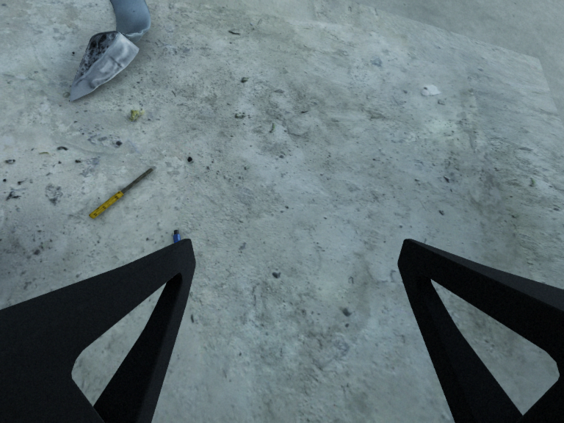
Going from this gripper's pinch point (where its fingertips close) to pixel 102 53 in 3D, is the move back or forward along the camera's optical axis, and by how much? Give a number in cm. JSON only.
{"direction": "forward", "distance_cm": 74.9}

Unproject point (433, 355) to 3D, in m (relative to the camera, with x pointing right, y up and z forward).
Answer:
(0.052, -0.050, 0.086)

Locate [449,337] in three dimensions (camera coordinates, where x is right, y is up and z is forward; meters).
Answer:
(0.056, -0.042, 0.083)

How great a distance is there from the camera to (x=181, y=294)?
0.096m

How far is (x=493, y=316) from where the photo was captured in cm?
6.2

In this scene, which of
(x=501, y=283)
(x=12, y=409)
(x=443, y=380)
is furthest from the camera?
(x=443, y=380)

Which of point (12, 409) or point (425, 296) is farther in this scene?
point (425, 296)

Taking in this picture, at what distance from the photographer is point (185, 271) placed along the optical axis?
0.099 metres

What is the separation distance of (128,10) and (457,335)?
1443 mm

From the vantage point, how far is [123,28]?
0.995 meters

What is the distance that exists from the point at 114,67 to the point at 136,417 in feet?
3.745

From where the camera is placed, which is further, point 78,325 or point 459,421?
point 459,421

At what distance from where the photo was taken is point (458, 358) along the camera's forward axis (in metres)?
0.080

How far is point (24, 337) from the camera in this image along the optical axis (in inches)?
1.58

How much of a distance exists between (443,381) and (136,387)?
0.316ft

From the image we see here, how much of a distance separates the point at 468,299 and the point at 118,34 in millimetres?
1159

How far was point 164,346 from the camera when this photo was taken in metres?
0.084

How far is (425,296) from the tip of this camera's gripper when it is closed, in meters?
0.051

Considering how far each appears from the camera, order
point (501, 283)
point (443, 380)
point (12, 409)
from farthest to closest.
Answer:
point (443, 380)
point (501, 283)
point (12, 409)

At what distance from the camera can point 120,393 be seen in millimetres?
74

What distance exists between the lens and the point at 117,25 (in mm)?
1011

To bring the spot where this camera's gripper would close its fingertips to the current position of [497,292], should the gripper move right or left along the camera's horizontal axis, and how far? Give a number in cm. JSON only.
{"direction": "right", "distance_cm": 4.6}

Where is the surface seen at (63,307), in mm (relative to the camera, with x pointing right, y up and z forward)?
(-43, -19, 49)

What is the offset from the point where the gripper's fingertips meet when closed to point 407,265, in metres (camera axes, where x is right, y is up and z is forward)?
(0.045, -0.005, -0.007)

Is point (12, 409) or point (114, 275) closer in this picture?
point (12, 409)

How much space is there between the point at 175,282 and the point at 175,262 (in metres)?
0.011

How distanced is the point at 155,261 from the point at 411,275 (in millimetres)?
93
